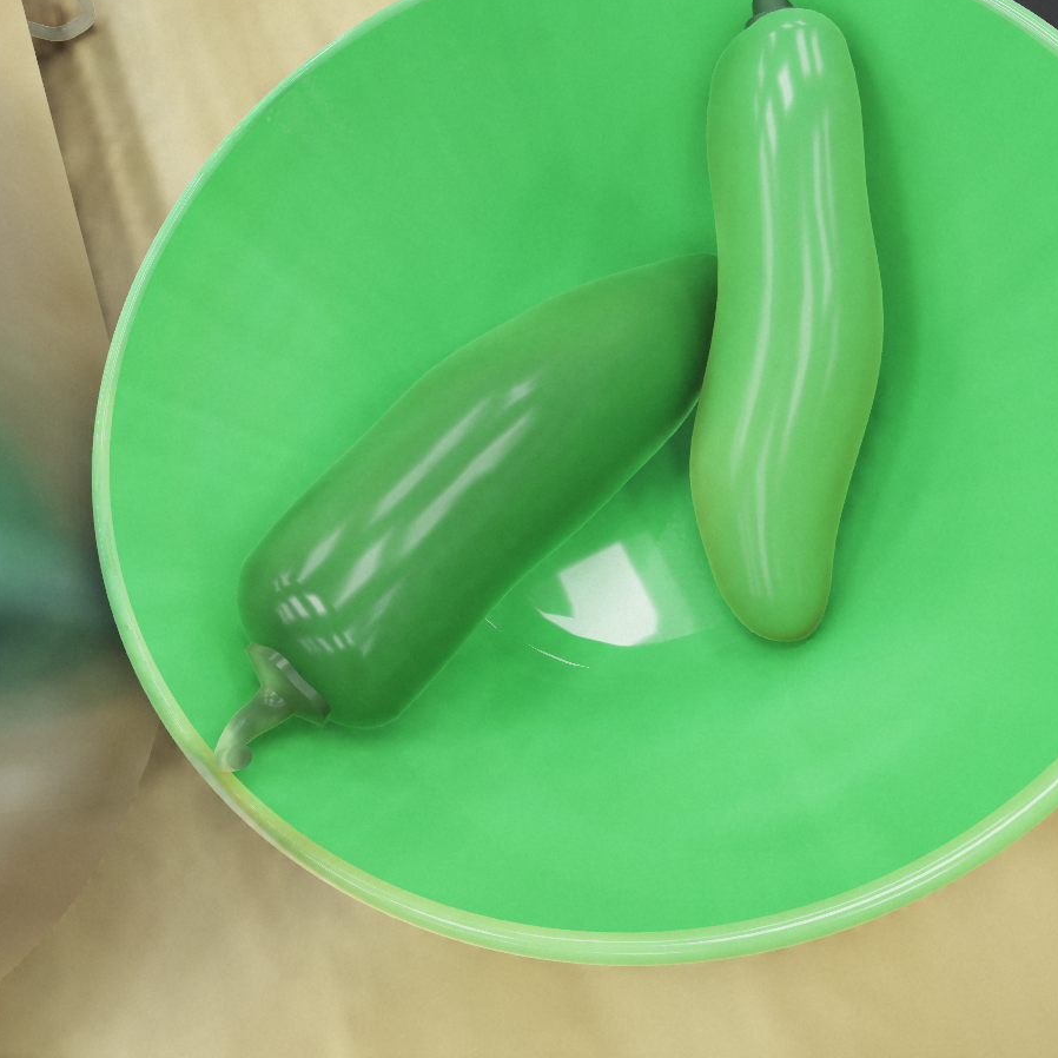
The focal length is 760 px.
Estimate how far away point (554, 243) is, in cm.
17.8
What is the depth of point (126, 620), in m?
0.109
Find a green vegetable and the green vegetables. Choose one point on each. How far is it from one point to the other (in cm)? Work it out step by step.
Green vegetable: pixel (811, 157), depth ≈ 12.1 cm
Green vegetables: pixel (355, 634), depth ≈ 10.0 cm
Gap across the image ≈ 9.8 cm
Depth gap = 12.1 − 10.0 = 2.1 cm
Total distance = √(gap across the image² + depth gap²) = √(9.8² + 2.1²) = 10.0 cm
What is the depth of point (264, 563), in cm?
10.6
